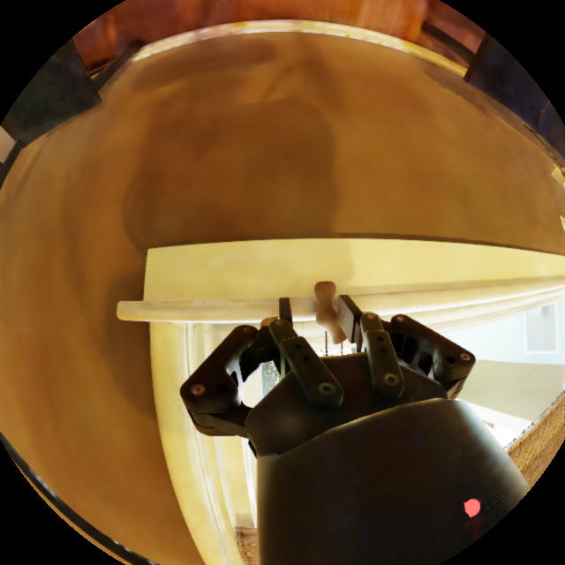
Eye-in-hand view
Which direction, left or right, aligns the end effector with the spot at column 144, row 146?
a: right
b: left
b: left
How much space is there between your fingertips and the spot at column 247, row 157?
a: 126 mm
b: 221 mm
b: 221 mm
How far must I push the gripper forward so the fingertips line up with the spot at column 144, row 146?
a: 191 mm
b: 125 mm
a: 191 mm
The spot at column 375, row 245 within 50 mm of the fingers' ends?
a: No
b: Yes
a: No
